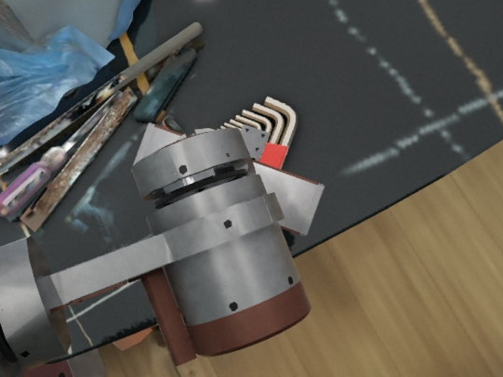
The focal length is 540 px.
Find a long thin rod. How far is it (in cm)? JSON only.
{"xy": [147, 64], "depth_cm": 65.1}
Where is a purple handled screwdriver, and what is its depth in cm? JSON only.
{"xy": [11, 195], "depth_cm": 59.8}
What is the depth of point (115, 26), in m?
0.671
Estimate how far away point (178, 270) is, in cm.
26.4
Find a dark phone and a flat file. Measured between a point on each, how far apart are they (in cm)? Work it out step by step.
Dark phone: pixel (161, 95), depth ≈ 65.2 cm
Flat file: pixel (34, 223), depth ≈ 61.1 cm
Offset in the image plane ≈ 20.4 cm
Depth offset = 65.2 - 61.1 = 4.1 cm
Total distance = √(offset in the image plane² + depth offset²) = √(20.4² + 4.1²) = 20.8 cm
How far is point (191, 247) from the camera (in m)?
0.256
